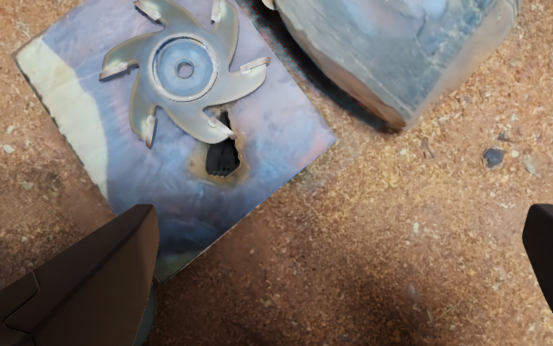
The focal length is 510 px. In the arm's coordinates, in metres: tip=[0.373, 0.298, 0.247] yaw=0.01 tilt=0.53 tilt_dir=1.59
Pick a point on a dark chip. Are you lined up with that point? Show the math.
Dark chip: pixel (488, 161)
Going straight down, the gripper lands at: (295, 206)
Gap right in the image ~ 0.174 m
Gap up in the image ~ 0.040 m
Image right, in the arm's axes = (cos(yaw), sin(yaw)) = (cos(0.01), sin(0.01)) = (1.000, 0.010)
Image up, in the arm's axes = (-sin(yaw), cos(yaw)) = (-0.010, 1.000)
Move = gap right * image right + gap up * image up = 0.174 * (1.000, 0.010) + 0.040 * (-0.010, 1.000) = (0.174, 0.042) m
Target = tip + move = (0.373, 0.298) + (0.174, 0.042) = (0.547, 0.340) m
Length of the move = sqrt(0.174**2 + 0.042**2) = 0.179 m
Lined up (within 0.02 m)? 0.179 >= 0.02, so no
